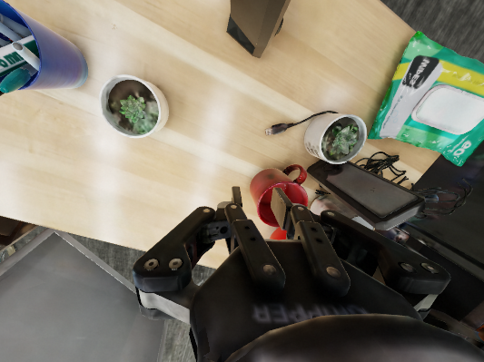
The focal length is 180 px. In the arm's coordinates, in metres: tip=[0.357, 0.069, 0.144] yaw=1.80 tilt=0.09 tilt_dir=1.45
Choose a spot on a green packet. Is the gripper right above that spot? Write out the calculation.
Green packet: at (459, 107)
Where the gripper would land: (231, 152)
Error right in the picture: about 0.385 m
Error up in the picture: about 0.094 m
Picture right, in the arm's axes = (cos(yaw), sin(yaw)) = (cos(1.80), sin(1.80)) = (-0.227, 0.974)
Picture up, in the arm's axes = (-sin(yaw), cos(yaw)) = (-0.974, -0.227)
Move = error right * picture right + error up * picture up = 0.385 * (-0.227, 0.974) + 0.094 * (-0.974, -0.227) = (-0.179, 0.354) m
Goal = tip + move = (0.357, 0.069) + (-0.179, 0.354) = (0.178, 0.423) m
Length of the move = sqrt((-0.179)^2 + 0.354^2) = 0.397 m
Lined up (within 0.02 m)? 0.397 >= 0.02, so no
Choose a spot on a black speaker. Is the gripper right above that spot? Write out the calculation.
Black speaker: at (368, 189)
Where the gripper would land: (231, 152)
Error right in the picture: about 0.184 m
Error up in the picture: about -0.022 m
Picture right, in the arm's axes = (cos(yaw), sin(yaw)) = (cos(1.80), sin(1.80)) = (-0.227, 0.974)
Picture up, in the arm's axes = (-sin(yaw), cos(yaw)) = (-0.974, -0.227)
Move = error right * picture right + error up * picture up = 0.184 * (-0.227, 0.974) + (-0.022) * (-0.974, -0.227) = (-0.020, 0.184) m
Goal = tip + move = (0.357, 0.069) + (-0.020, 0.184) = (0.337, 0.253) m
Length of the move = sqrt((-0.020)^2 + 0.184^2) = 0.185 m
Lined up (within 0.02 m)? 0.185 >= 0.02, so no
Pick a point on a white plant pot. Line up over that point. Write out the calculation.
White plant pot: at (148, 111)
Where the gripper would land: (231, 152)
Error right in the picture: about -0.131 m
Error up in the picture: about 0.068 m
Picture right, in the arm's axes = (cos(yaw), sin(yaw)) = (cos(1.80), sin(1.80)) = (-0.227, 0.974)
Picture up, in the arm's axes = (-sin(yaw), cos(yaw)) = (-0.974, -0.227)
Move = error right * picture right + error up * picture up = -0.131 * (-0.227, 0.974) + 0.068 * (-0.974, -0.227) = (-0.036, -0.143) m
Goal = tip + move = (0.357, 0.069) + (-0.036, -0.143) = (0.321, -0.074) m
Length of the move = sqrt((-0.036)^2 + (-0.143)^2) = 0.147 m
Lined up to begin with (within 0.02 m)? 0.147 >= 0.02, so no
